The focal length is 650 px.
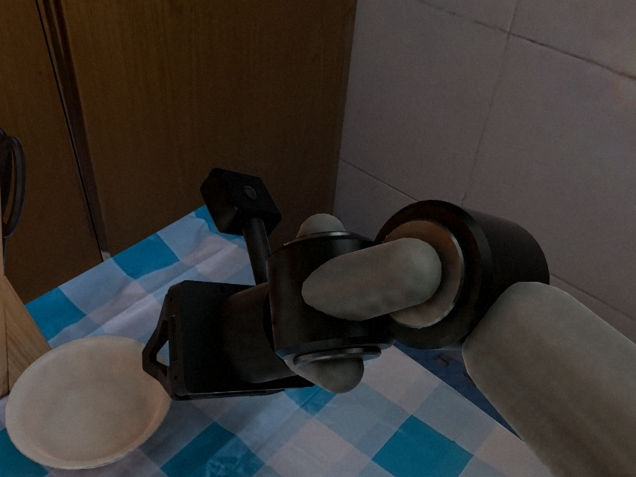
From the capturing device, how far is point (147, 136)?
0.593 metres

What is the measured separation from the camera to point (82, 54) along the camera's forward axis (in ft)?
1.636

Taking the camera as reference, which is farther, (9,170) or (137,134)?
(137,134)

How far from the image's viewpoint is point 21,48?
464 millimetres

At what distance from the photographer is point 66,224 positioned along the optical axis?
57.4cm

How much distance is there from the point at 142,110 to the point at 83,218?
11.3 cm

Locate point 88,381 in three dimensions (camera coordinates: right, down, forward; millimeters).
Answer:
(-178, 112, 496)

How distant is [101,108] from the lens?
537mm

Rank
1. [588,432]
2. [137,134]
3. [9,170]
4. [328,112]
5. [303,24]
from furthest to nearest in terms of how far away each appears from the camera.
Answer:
[328,112]
[303,24]
[137,134]
[9,170]
[588,432]

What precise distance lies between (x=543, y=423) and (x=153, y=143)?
1.529ft

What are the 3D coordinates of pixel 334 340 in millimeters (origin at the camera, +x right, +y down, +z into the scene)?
(7, 44, 279)

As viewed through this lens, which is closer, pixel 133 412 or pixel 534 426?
pixel 534 426

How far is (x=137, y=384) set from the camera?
1.622 ft

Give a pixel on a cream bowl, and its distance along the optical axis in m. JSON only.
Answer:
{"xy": [87, 418], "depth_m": 0.481}

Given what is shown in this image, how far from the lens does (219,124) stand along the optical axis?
2.182 feet

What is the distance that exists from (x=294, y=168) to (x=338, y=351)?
1.808 feet

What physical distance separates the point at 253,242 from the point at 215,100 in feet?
0.952

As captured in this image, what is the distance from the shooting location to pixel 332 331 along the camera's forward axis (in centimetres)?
28.0
